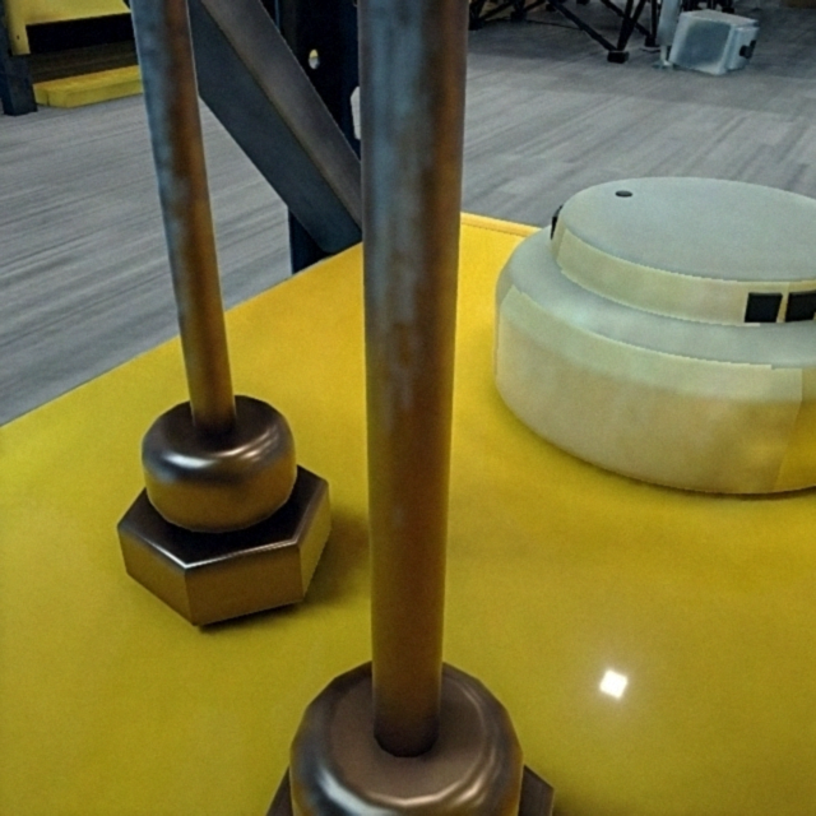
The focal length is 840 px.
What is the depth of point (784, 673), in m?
0.136
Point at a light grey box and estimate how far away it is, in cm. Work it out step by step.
Location: (705, 41)
Edge pixels: (676, 32), (753, 52)
Apparent size = √((753 − 676)² + (52 − 32)²) = 80 px
True size ≈ 18.1 cm
Distance = focal length × true size ÷ apparent size = 840 × 18.1 ÷ 80 = 190.1 cm
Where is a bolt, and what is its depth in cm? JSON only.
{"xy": [412, 715], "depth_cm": 8.3}
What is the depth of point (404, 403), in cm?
6.4
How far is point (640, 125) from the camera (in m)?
1.475
